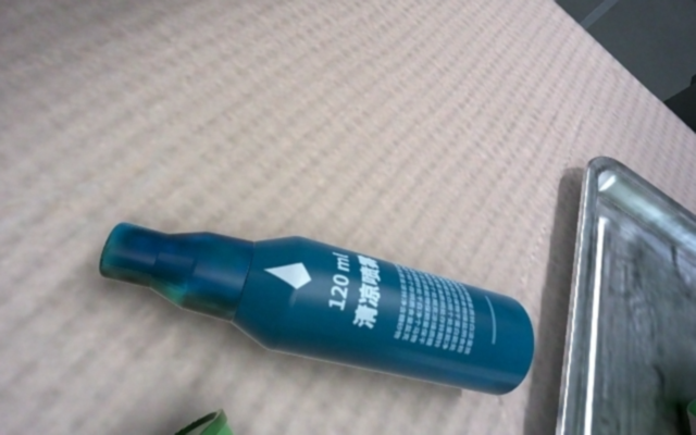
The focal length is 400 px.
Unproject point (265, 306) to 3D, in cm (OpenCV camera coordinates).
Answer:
(-2.6, 2.8, 12.6)

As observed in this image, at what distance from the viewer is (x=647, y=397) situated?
21.9 cm

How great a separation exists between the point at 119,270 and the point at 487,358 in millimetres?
130

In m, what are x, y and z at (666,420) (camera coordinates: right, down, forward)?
(0.174, 0.111, 0.218)

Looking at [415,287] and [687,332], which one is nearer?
[415,287]

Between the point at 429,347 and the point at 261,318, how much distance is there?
59 millimetres

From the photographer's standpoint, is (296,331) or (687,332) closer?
(296,331)

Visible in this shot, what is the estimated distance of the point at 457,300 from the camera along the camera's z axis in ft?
0.488

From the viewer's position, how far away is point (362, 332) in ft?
0.436

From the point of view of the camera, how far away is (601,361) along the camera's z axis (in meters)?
0.216

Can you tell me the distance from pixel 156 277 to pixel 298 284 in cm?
4.5

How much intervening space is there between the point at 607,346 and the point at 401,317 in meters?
0.157

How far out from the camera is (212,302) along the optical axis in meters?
0.127

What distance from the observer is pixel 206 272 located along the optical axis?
125mm

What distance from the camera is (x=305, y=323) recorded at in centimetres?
12.8

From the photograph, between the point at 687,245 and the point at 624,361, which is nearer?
the point at 624,361

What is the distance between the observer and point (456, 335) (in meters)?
0.143
